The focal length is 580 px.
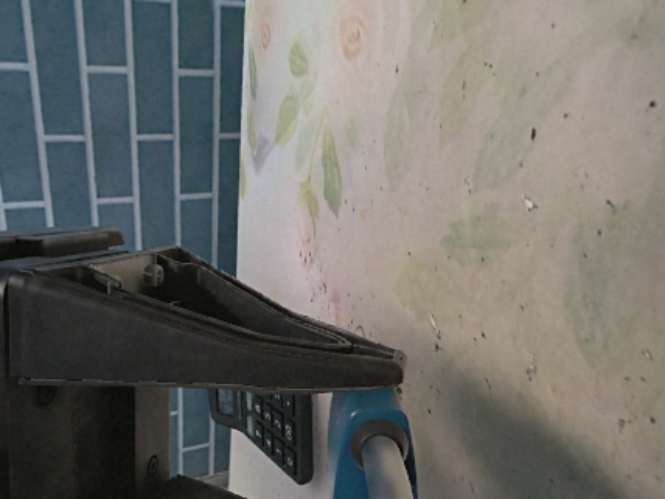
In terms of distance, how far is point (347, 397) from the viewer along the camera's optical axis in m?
0.119

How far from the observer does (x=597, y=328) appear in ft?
0.587

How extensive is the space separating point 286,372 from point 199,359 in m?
0.018

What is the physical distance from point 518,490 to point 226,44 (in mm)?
481

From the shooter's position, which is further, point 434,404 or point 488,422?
point 434,404

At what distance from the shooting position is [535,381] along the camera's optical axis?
204mm

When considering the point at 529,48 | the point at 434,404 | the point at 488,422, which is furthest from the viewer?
the point at 434,404

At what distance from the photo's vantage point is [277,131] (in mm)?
433

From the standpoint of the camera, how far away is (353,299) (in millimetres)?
333

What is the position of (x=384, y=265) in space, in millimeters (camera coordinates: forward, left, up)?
(297, -26, -8)

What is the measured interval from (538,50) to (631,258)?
0.074m

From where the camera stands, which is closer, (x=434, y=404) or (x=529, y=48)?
(x=529, y=48)

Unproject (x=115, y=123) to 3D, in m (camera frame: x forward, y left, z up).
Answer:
(0.544, 0.206, 0.119)

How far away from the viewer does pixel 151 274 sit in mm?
146

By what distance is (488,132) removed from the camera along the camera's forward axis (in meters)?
0.218

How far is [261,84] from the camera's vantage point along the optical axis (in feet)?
1.506

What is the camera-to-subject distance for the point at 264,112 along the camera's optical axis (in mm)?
457

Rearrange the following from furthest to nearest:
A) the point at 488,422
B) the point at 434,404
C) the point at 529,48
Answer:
the point at 434,404 > the point at 488,422 > the point at 529,48

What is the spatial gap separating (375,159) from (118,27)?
339mm

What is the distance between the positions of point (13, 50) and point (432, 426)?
460mm

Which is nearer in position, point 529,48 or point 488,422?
point 529,48

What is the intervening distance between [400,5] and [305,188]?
5.86 inches

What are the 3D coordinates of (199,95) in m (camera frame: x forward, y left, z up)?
(0.569, 0.131, 0.150)
